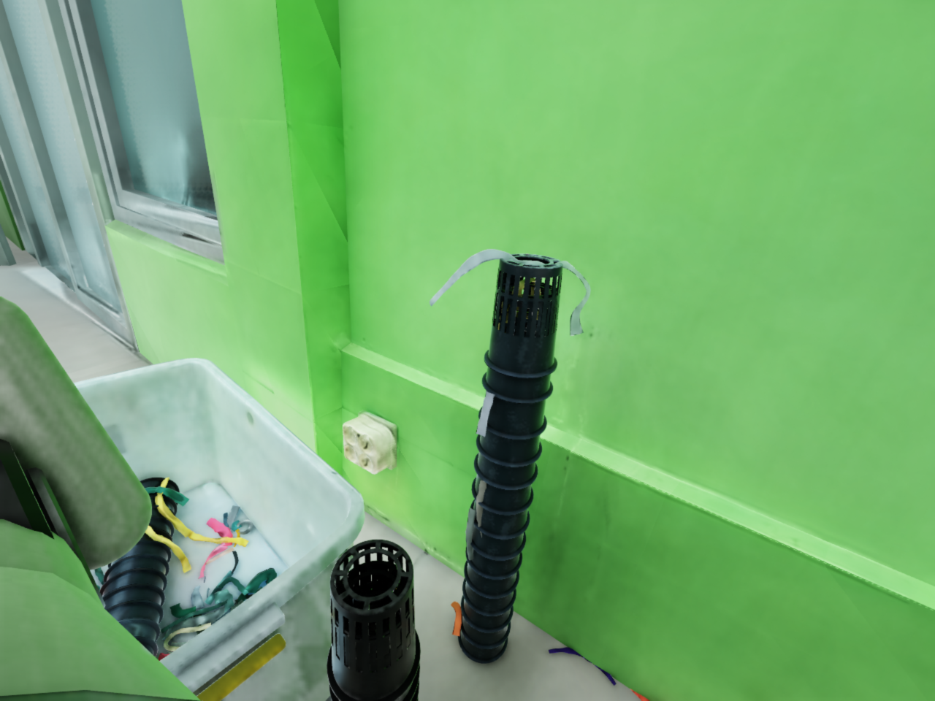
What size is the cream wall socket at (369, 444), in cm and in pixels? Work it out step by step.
Physical size ≈ 10.6 cm
Edges: (369, 412), (369, 472)
Size in pixels = 472 - 412 = 60 px
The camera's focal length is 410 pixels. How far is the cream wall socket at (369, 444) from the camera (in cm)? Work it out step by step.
Distance = focal length * physical size / size in pixels = 410 * 10.6 / 60 = 72.4 cm
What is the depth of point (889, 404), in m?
0.378
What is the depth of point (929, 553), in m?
0.396
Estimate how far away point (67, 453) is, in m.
0.146
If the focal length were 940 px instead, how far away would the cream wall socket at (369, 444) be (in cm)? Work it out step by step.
Distance = focal length * physical size / size in pixels = 940 * 10.6 / 60 = 166.1 cm
